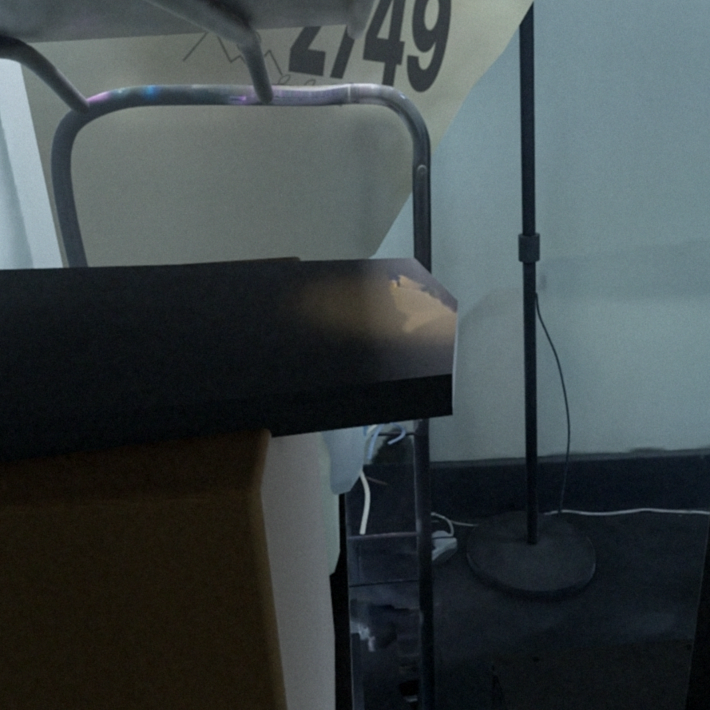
> depth from camera for the black flat slab @ (x=46, y=381)
Measure in cm.
It's 18.5 cm away.
> Which is farther from the spot the photo was taken from, the black floor stand @ (x=517, y=553) or the spot at (x=267, y=97)?
The black floor stand @ (x=517, y=553), I'd say.
> Compute the depth of the spot at (x=427, y=78) in camera coordinates. Measure in cm.
The spot at (x=427, y=78) sits about 77.1 cm away.
> How far is the spot at (x=428, y=683) from where the picture was taken in cm?
Roughly 106.6 cm from the viewpoint.
> Distance of the spot at (x=608, y=534) from camera < 200 cm?
yes
> Range to the spot at (x=89, y=319) in cm?
About 23.5 cm.
> The spot at (x=293, y=519) nearer to the lens than the spot at (x=556, y=486)?
yes
> Tell me the distance between the black floor stand @ (x=517, y=553) and the black flat slab @ (x=46, y=381). Measure in cm.
Straight line: 151.7 cm.
